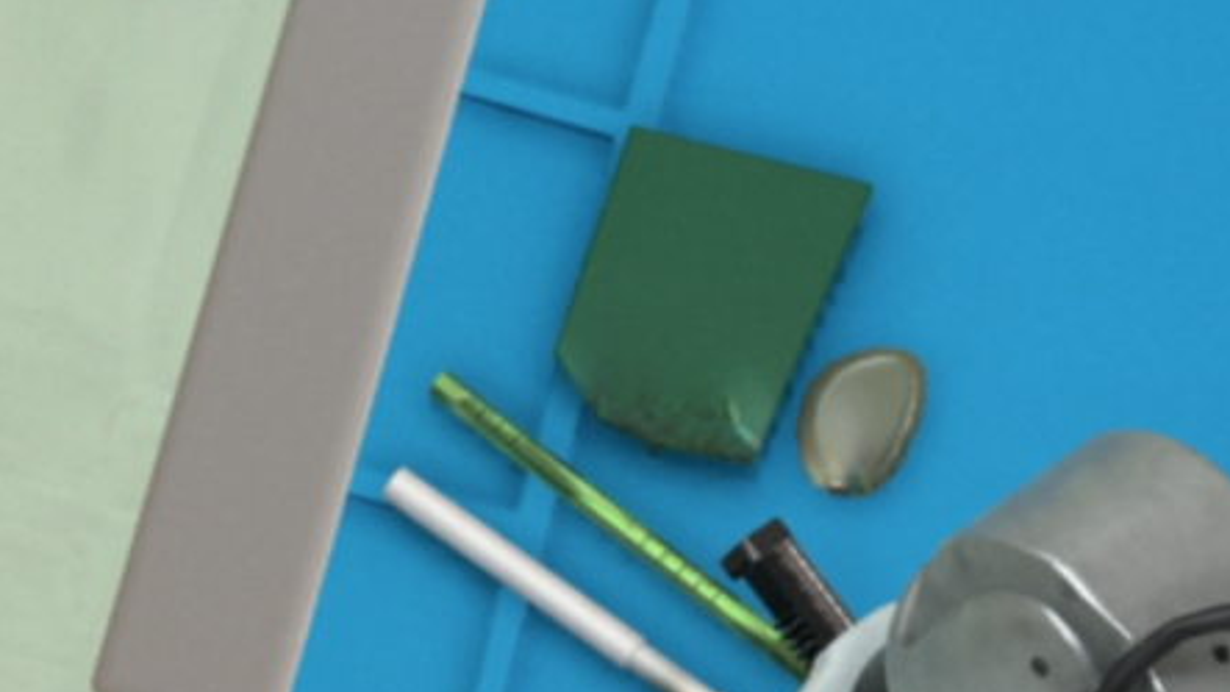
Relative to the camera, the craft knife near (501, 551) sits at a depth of 1.32 m.
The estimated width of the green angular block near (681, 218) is 0.05 m.
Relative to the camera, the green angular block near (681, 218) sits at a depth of 1.34 m.
